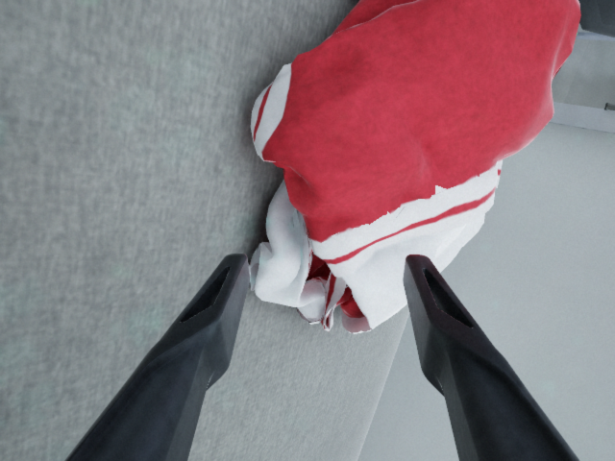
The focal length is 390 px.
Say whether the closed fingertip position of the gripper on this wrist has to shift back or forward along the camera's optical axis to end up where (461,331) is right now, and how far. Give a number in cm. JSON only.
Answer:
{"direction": "back", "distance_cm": 2.5}

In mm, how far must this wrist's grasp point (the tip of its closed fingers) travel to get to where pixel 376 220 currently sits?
56

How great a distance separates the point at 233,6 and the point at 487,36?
0.090m

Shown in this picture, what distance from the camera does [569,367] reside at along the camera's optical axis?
51.1 cm

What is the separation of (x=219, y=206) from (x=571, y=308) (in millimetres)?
539

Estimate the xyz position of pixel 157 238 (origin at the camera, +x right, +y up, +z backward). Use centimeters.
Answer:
(-5.3, -0.3, -13.7)

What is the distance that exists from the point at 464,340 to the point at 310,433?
24.9cm

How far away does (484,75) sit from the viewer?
140mm

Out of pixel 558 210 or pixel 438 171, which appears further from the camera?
pixel 558 210

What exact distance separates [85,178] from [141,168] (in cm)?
1.7

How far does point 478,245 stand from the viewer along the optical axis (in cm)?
58.9

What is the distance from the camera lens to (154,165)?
0.421 ft

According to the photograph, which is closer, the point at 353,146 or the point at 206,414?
the point at 353,146

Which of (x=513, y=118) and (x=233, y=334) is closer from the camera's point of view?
(x=233, y=334)

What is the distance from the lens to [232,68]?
138 mm

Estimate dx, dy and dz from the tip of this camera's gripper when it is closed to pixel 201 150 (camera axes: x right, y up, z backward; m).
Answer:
(-0.043, 0.036, -0.045)

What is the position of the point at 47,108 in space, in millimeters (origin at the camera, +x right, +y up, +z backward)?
(-69, 33, -103)

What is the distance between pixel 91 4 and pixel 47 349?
0.340 feet

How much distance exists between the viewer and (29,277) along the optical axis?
0.372ft

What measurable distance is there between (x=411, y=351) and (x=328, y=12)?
0.585 meters

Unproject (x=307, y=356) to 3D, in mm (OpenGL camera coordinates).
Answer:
(0, -78, -238)

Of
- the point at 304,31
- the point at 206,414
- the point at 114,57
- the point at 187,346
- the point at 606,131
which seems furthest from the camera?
the point at 606,131

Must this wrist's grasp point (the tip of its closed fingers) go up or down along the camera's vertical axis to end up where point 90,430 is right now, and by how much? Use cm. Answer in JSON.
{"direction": "down", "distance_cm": 2.1}

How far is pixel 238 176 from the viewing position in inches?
6.09

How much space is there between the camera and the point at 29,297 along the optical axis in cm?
11.5

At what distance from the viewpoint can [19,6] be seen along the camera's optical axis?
9.3 centimetres

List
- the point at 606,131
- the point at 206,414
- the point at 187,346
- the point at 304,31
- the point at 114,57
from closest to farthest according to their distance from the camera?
the point at 187,346 < the point at 114,57 < the point at 304,31 < the point at 206,414 < the point at 606,131
